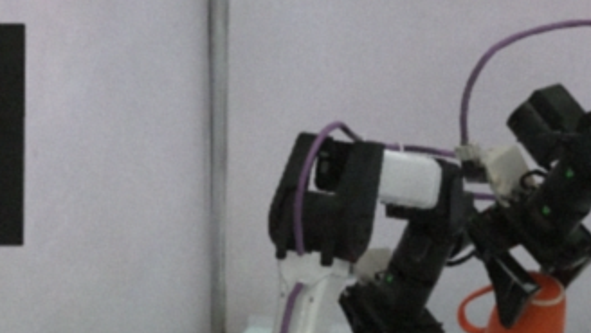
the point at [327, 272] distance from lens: 3.63 metres
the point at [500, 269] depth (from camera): 3.68 metres
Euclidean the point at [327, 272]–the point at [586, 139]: 0.30 metres
